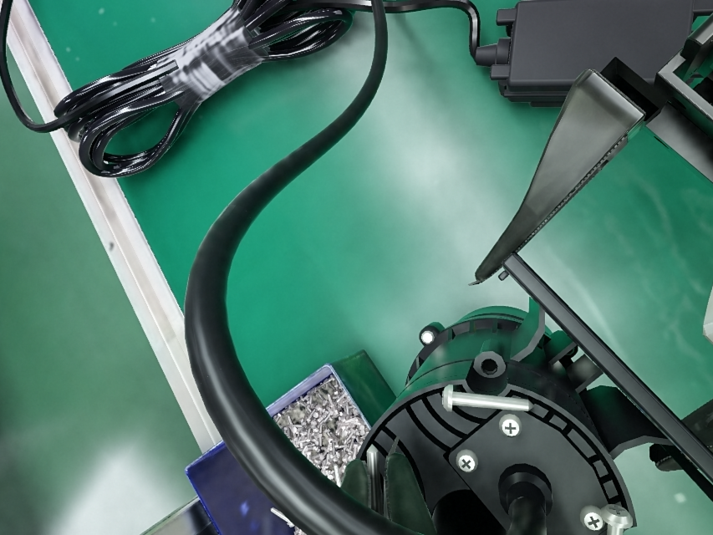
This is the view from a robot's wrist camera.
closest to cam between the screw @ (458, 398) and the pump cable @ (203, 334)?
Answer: pump cable
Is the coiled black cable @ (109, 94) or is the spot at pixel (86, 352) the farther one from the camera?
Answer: spot at pixel (86, 352)
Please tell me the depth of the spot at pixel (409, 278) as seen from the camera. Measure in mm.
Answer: 294
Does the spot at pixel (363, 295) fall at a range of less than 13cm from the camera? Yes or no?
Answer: No
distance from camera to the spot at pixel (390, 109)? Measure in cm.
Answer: 29.9
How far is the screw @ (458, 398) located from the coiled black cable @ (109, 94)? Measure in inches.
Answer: 12.4
